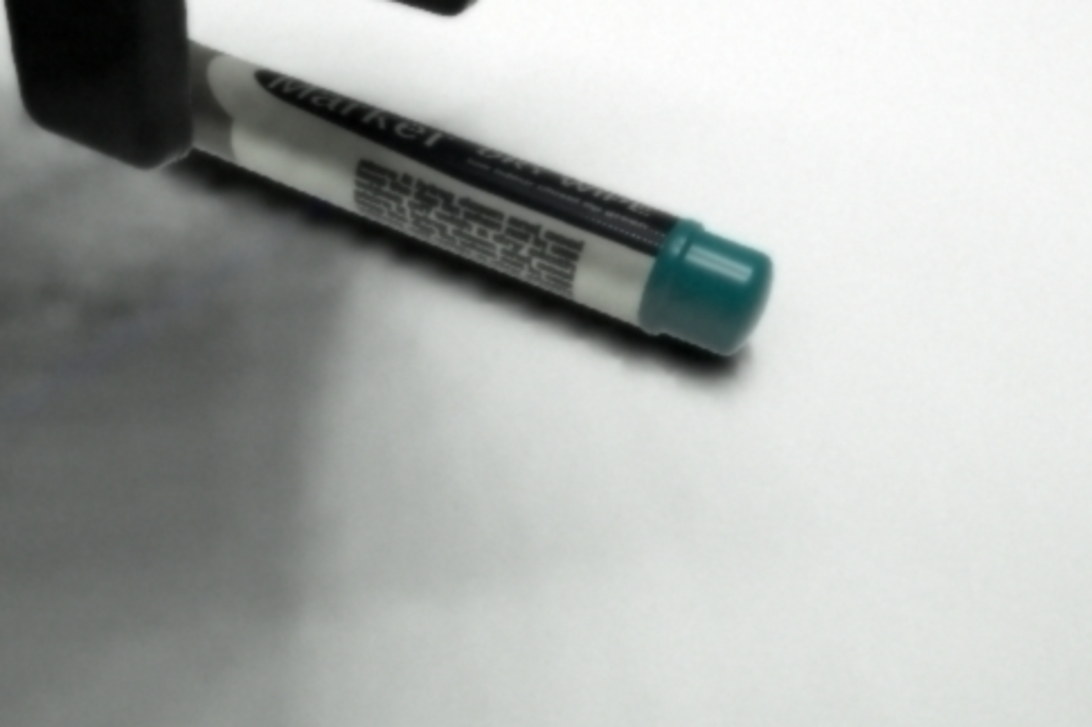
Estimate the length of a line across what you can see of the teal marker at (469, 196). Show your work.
Real size ≈ 1.6 cm
Opposite edges: (450, 251), (488, 146)
Apparent size = sqrt((488 - 450)^2 + (251 - 146)^2) = 112 px
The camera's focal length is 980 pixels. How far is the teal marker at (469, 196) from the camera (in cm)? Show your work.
Depth = focal length * real size / apparent size = 980 * 1.6 / 112 = 14.0 cm
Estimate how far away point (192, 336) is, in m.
0.13
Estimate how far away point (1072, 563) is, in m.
0.11
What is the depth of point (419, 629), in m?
0.09
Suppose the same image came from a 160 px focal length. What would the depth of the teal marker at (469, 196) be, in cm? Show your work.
Depth = focal length * real size / apparent size = 160 * 1.6 / 112 = 2.3 cm
